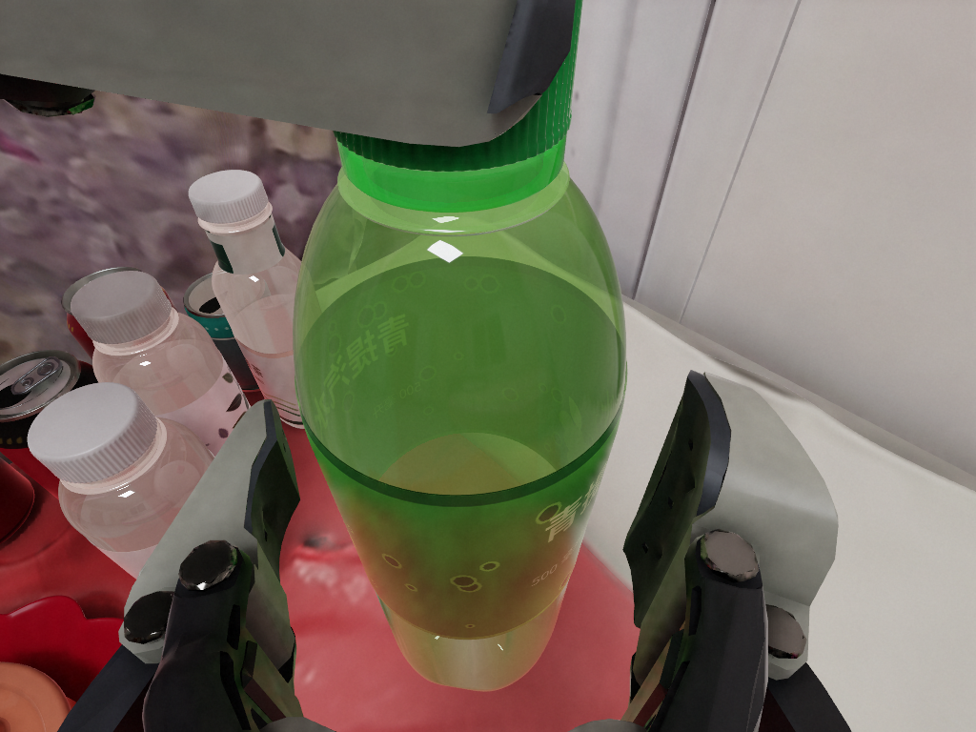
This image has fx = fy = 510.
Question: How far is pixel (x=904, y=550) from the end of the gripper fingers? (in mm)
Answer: The fingertips are 392 mm from pixel (x=904, y=550).

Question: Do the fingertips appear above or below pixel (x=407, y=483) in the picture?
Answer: The fingertips appear above pixel (x=407, y=483) in the picture.

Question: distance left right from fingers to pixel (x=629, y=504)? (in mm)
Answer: Just about 109 mm right.

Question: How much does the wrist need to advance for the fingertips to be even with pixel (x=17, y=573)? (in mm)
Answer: About 77 mm, forward only.

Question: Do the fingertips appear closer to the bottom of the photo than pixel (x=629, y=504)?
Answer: No.

